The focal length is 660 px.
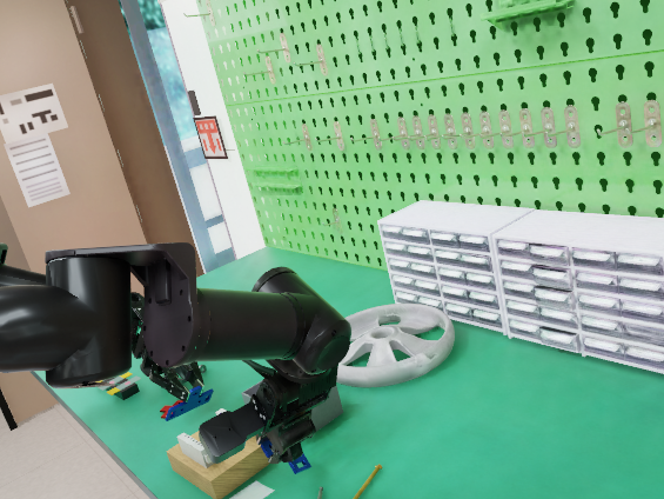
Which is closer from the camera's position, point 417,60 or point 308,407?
point 308,407

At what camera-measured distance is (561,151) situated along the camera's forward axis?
49.46 inches

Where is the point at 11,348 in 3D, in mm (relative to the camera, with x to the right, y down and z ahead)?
(-269, 83, 551)

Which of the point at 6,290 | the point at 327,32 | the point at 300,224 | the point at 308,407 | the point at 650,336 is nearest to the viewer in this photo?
the point at 6,290

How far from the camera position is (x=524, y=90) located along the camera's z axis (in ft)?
4.16

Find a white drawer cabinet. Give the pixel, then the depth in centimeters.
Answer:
[584, 270], 112.4 centimeters

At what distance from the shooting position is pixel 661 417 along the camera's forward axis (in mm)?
990

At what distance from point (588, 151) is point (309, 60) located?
821 mm

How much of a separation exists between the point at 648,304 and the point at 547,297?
175mm

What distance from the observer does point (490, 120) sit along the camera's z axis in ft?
4.46

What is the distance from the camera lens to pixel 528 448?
992 millimetres

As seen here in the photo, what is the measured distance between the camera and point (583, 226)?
118.7cm

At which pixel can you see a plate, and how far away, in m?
[187,407], 1.245 m

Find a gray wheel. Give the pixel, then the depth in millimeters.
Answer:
[380,359], 1312 millimeters

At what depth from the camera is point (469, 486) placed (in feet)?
3.10

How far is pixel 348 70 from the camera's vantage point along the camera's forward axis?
1645 millimetres

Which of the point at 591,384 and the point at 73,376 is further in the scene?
the point at 591,384

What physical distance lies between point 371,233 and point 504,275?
600mm

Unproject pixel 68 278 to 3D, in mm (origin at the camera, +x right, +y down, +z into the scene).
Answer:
(-238, 26, 595)

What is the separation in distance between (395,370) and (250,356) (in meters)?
0.60
